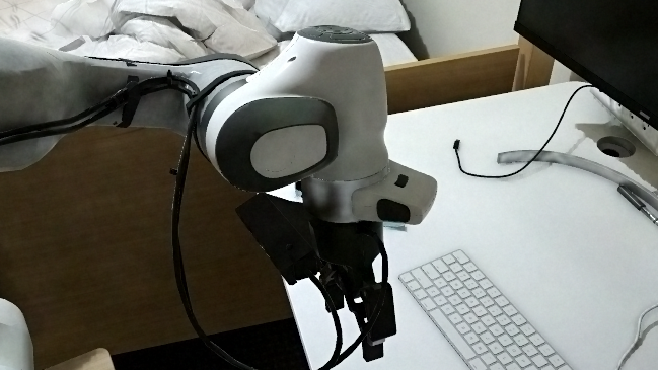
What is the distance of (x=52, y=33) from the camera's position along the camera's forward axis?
2.241 meters

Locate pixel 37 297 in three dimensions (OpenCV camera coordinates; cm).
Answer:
(-68.7, 26.5, 156.1)

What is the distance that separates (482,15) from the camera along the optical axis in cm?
196.5

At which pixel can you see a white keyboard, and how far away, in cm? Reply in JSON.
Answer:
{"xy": [459, 300], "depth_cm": 103.5}

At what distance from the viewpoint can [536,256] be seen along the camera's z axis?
1111 millimetres

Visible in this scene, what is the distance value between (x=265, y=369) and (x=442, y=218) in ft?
3.475

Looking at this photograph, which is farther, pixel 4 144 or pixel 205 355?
pixel 205 355

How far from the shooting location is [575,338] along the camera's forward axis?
3.257ft

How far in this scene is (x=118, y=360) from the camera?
2059 millimetres

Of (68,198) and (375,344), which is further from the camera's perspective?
(68,198)

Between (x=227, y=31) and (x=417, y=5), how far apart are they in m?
0.741

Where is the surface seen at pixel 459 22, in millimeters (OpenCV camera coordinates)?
(385, -482, 2112)

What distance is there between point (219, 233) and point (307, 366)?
25.64 inches

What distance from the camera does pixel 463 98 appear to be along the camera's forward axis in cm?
154.0

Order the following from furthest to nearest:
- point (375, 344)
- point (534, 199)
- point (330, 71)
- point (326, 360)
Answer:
point (534, 199), point (326, 360), point (375, 344), point (330, 71)

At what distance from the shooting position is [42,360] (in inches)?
66.93

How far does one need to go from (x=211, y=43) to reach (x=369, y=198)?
146.9 cm

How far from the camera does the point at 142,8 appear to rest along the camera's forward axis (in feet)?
6.388
